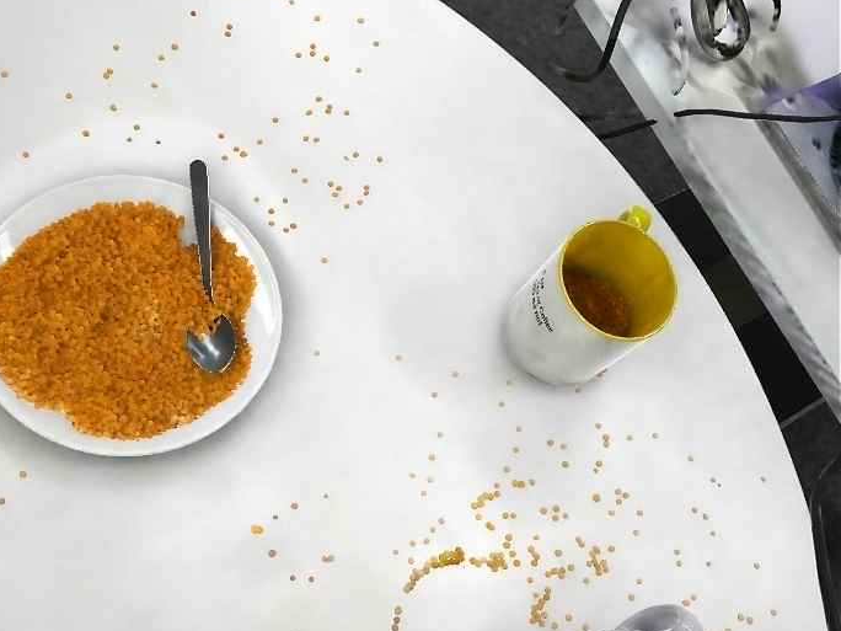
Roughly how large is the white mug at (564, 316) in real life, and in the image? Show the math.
Real size ~ 12.1 cm
Edges: (510, 354), (662, 249)
Apparent size = sqrt((662 - 510)**2 + (354 - 249)**2) = 185 px
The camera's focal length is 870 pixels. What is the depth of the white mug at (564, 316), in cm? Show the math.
Distance = focal length * real size / apparent size = 870 * 12.1 / 185 = 56.9 cm
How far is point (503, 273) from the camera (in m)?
0.639
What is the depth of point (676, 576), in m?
0.609
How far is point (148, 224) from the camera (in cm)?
57.5
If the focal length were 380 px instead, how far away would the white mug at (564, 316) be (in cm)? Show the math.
Distance = focal length * real size / apparent size = 380 * 12.1 / 185 = 24.9 cm
